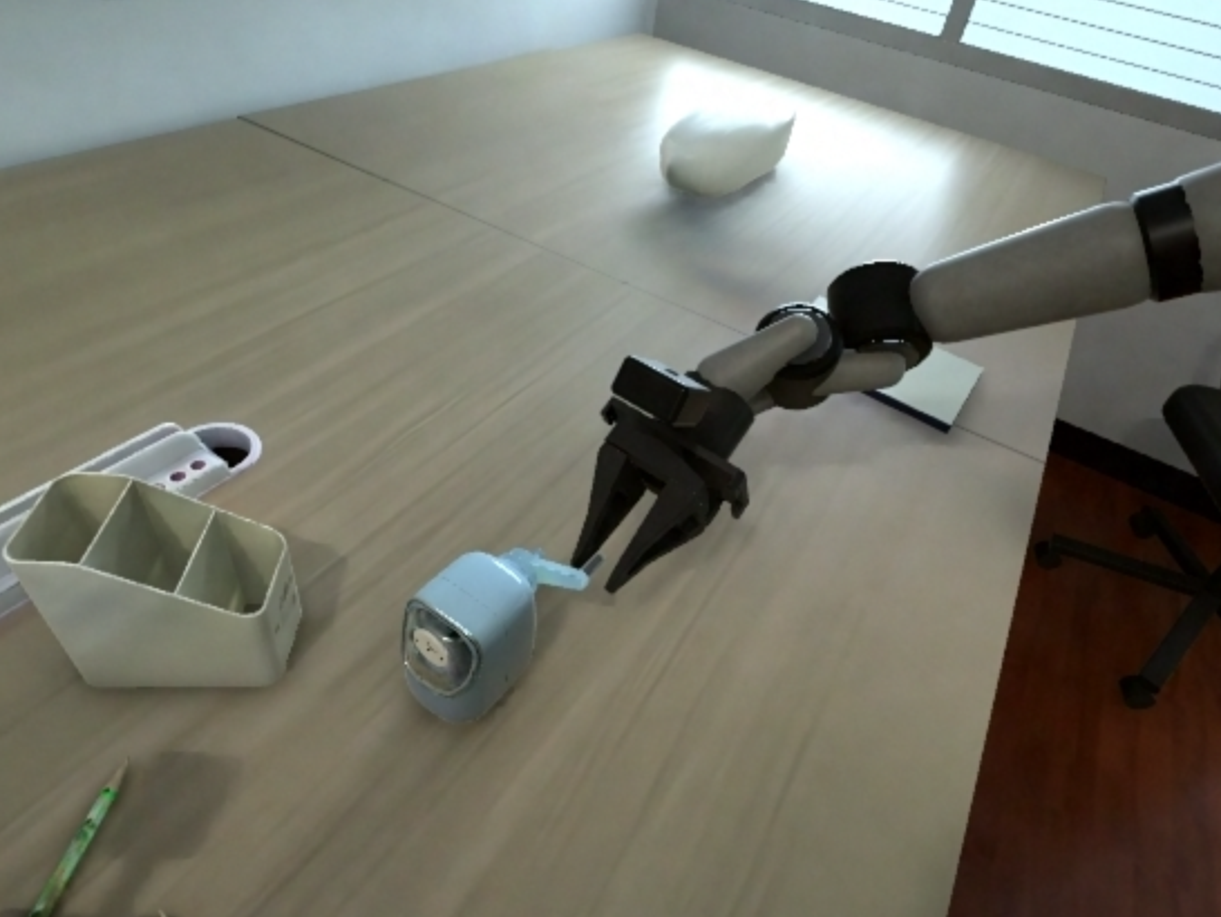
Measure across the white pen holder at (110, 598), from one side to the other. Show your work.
True size ≈ 12.5 cm
Edges: (152, 483), (152, 686)
Size in the image = 686 - 483 = 203 px
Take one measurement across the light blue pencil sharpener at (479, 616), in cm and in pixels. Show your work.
True size ≈ 10.7 cm
Edges: (417, 699), (529, 552)
Size in the image = sqrt((529 - 417)^2 + (699 - 552)^2) = 185 px
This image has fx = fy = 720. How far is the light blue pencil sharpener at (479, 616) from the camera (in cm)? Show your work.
Distance from the camera = focal length * true size / size in the image = 720 * 10.7 / 185 = 41.6 cm
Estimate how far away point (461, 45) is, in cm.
146.6
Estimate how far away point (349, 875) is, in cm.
38.0
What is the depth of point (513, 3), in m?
1.54
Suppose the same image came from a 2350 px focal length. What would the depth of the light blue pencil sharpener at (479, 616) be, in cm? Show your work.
Distance from the camera = focal length * true size / size in the image = 2350 * 10.7 / 185 = 135.9 cm
